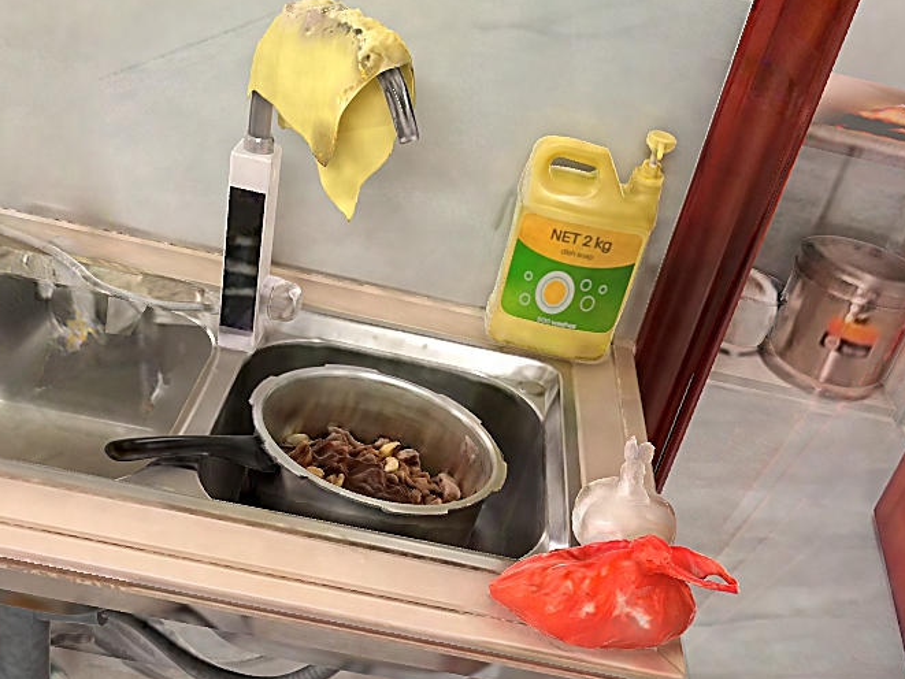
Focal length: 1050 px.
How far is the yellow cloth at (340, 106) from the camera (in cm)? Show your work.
True size ≈ 14.9 cm
Opposite edges: (254, 55), (394, 139)
Size in the image = sqrt((394 - 254)^2 + (139 - 55)^2) = 163 px
Depth = focal length * true size / size in the image = 1050 * 14.9 / 163 = 96.0 cm
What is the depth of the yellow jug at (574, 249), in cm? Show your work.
True size ≈ 23.9 cm
Opposite edges: (547, 354), (602, 146)
Size in the image = sqrt((602 - 547)^2 + (354 - 146)^2) = 215 px
Depth = focal length * true size / size in the image = 1050 * 23.9 / 215 = 116.7 cm
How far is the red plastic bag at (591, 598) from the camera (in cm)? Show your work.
True size ≈ 18.0 cm
Opposite edges: (509, 610), (734, 579)
Size in the image = sqrt((734 - 509)^2 + (610 - 579)^2) = 227 px
Depth = focal length * true size / size in the image = 1050 * 18.0 / 227 = 83.3 cm
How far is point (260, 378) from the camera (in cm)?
116.7
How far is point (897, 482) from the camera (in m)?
2.48
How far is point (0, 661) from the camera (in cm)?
122.1
